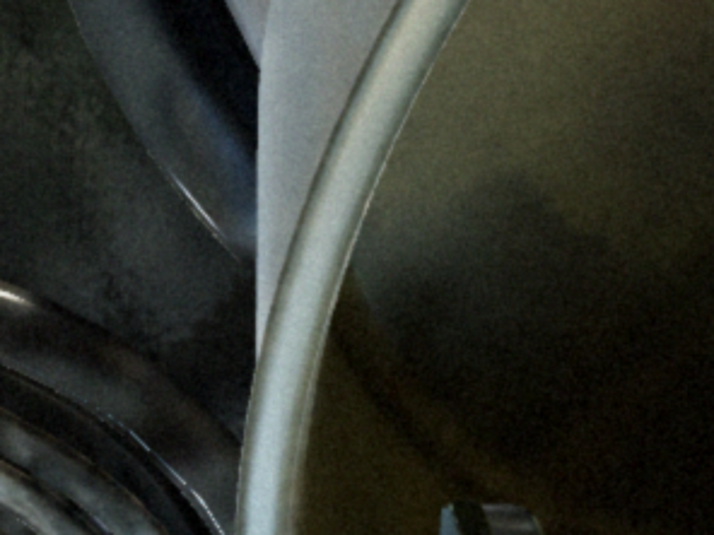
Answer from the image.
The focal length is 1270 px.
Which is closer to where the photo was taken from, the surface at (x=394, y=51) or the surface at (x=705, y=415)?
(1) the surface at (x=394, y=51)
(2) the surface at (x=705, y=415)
(1) the surface at (x=394, y=51)

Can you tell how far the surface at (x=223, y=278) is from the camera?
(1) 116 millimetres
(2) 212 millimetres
(2) 212 millimetres

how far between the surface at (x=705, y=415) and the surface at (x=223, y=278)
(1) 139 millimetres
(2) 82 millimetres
(2) 82 millimetres

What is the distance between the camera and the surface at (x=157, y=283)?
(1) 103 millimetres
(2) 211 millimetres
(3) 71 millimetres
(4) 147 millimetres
(2) 211 millimetres

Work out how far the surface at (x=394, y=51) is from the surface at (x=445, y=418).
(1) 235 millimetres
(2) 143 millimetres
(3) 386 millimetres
(2) 143 millimetres

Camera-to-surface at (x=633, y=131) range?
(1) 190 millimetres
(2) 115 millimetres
(1) 190 millimetres

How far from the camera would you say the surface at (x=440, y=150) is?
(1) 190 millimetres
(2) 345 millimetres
(1) 190 millimetres

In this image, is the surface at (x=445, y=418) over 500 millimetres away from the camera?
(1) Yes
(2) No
(2) No

